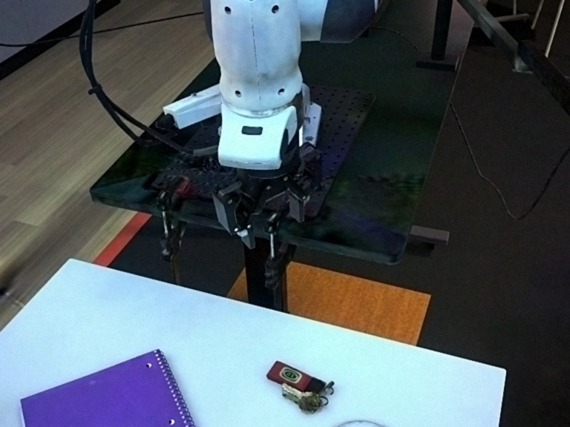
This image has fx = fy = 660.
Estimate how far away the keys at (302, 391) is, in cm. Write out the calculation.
Physical span ~ 9.4 cm
Endpoints: (268, 379), (328, 401)
Span in pixels = sqrt((328 - 268)**2 + (401 - 379)**2) = 64 px
Depth = focal length * physical span / span in pixels = 660 * 9.4 / 64 = 96.9 cm
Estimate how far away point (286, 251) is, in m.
1.113
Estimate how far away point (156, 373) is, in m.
0.965
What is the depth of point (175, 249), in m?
1.165
